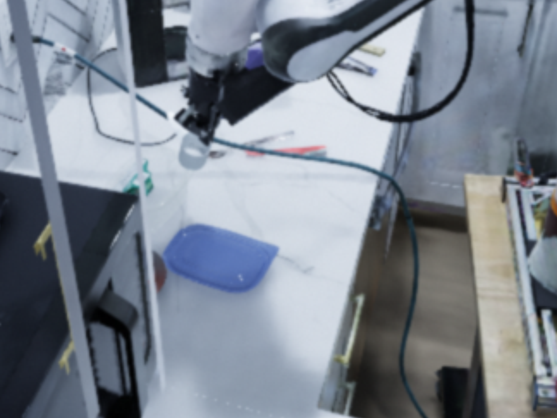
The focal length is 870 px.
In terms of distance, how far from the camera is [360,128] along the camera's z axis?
161.3 cm

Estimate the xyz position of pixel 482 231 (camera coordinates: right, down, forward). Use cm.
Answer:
(37.1, 3.8, 169.6)

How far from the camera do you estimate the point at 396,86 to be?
1714mm

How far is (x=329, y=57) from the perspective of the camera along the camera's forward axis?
3.575ft

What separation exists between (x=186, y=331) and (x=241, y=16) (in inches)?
17.81

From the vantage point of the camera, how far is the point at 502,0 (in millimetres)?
2192

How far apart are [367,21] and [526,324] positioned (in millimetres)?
653

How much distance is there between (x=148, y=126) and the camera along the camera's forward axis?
5.283ft

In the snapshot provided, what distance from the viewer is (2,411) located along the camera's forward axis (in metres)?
0.747

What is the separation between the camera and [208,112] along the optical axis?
4.192ft

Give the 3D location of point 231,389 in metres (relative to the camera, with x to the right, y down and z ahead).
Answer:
(-0.065, 0.238, 1.178)

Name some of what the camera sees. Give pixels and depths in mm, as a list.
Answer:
- blue plastic lid (210,253): 1353 mm

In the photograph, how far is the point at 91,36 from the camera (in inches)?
69.63
